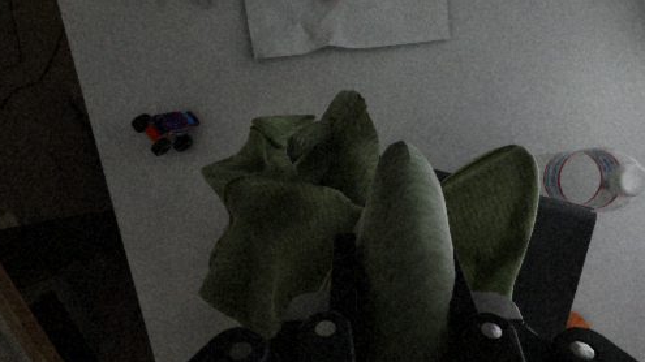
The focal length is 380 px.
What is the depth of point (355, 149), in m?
0.221
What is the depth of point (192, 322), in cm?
56.7
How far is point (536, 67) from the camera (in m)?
0.521
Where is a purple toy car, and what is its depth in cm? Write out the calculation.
Position in the image: (142, 123)
Opposite edges: (164, 113), (167, 152)
Size in the image = √((167 - 164)² + (152 - 113)²) = 39 px
Actual size ≈ 5.1 cm
Depth = focal length × actual size / size in the image = 380 × 5.1 / 39 = 49.7 cm
